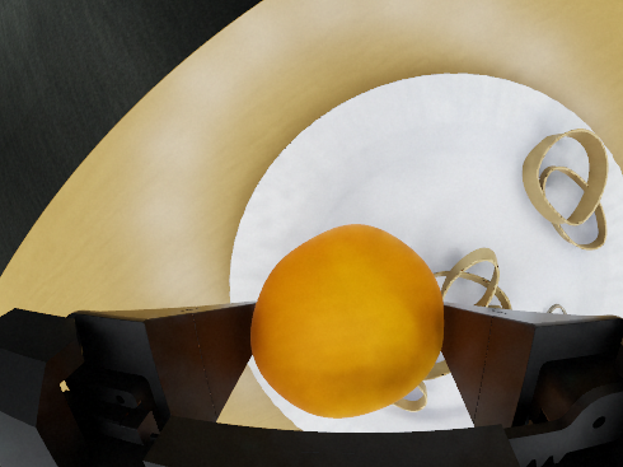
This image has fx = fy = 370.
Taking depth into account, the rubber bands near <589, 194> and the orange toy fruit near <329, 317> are 13.4 cm apart.
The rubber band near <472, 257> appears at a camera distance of 16.1 cm.
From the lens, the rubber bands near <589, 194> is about 15.3 cm away.
